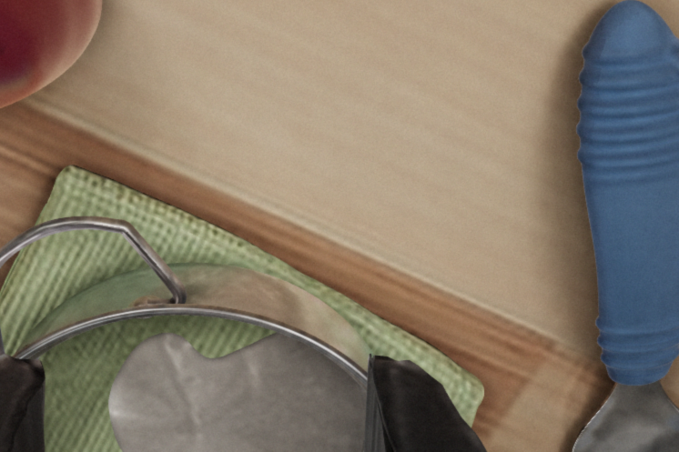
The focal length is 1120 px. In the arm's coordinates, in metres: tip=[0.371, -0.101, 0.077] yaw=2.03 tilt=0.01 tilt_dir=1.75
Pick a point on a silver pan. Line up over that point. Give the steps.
Silver pan: pixel (289, 382)
Spot straight below the gripper: (212, 315)
Gap right in the image ≈ 0.016 m
Gap up in the image ≈ -0.035 m
Image right, in the arm's axes = (cos(yaw), sin(yaw)) = (cos(2.03), sin(2.03)) = (-0.443, 0.896)
Image up, in the arm's axes = (-sin(yaw), cos(yaw)) = (-0.896, -0.443)
Move = gap right × image right + gap up × image up = 0.016 × (-0.443, 0.896) + (-0.035) × (-0.896, -0.443) = (0.024, 0.030) m
New position = tip + move = (0.371, -0.101) + (0.024, 0.030) = (0.395, -0.071) m
Distance to move = √(0.024² + 0.030²) = 0.038 m
Already lined up (within 0.02 m)? 0.038 ≥ 0.02, so no
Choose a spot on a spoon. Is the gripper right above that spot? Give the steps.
Spoon: pixel (658, 242)
Spot straight below the gripper: (212, 315)
Gap right in the image ≈ 0.088 m
Gap up in the image ≈ 0.004 m
Image right, in the arm's axes = (cos(yaw), sin(yaw)) = (cos(2.03), sin(2.03)) = (-0.443, 0.896)
Image up, in the arm's axes = (-sin(yaw), cos(yaw)) = (-0.896, -0.443)
Move = gap right × image right + gap up × image up = 0.088 × (-0.443, 0.896) + 0.004 × (-0.896, -0.443) = (-0.043, 0.077) m
New position = tip + move = (0.371, -0.101) + (-0.043, 0.077) = (0.328, -0.024) m
Distance to move = √((-0.043)² + 0.077²) = 0.088 m
Lined up (within 0.02 m)? 0.088 ≥ 0.02, so no
